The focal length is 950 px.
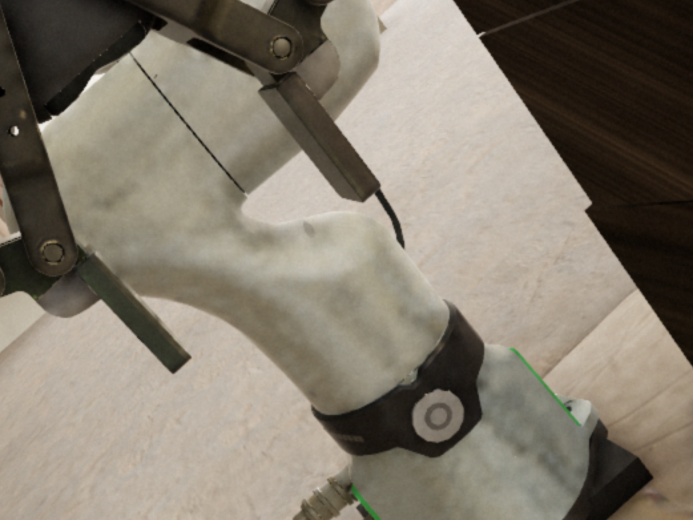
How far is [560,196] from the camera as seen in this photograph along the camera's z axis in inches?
43.58

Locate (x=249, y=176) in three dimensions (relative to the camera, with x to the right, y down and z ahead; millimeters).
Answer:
(-57, -48, 552)

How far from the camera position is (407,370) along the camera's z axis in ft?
1.897

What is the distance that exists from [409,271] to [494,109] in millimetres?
996

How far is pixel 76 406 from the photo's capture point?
5.804ft

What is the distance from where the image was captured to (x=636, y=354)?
76.3 centimetres

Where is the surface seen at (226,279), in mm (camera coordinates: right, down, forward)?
(-70, 12, 546)

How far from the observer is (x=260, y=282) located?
54.8 centimetres

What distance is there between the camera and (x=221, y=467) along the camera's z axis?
3.603 ft

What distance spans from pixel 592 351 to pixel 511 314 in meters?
0.154

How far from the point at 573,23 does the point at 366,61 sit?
0.112 m

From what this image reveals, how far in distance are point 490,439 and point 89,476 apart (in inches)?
37.04

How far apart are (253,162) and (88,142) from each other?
0.093 meters

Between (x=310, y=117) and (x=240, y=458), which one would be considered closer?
(x=310, y=117)

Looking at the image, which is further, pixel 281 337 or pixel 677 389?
pixel 677 389

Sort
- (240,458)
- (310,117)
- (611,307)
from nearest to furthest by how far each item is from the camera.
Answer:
(310,117) → (611,307) → (240,458)

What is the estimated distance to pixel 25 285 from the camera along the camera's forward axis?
0.753 ft

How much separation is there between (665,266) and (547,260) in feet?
1.250

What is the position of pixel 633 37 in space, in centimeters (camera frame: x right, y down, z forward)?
(14.2, -11.0, 50.2)

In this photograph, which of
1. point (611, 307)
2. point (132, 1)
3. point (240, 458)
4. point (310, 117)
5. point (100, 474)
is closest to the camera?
point (132, 1)

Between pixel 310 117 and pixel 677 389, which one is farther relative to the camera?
pixel 677 389

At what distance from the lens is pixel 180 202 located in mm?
530

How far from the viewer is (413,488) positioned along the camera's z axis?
60.7 centimetres
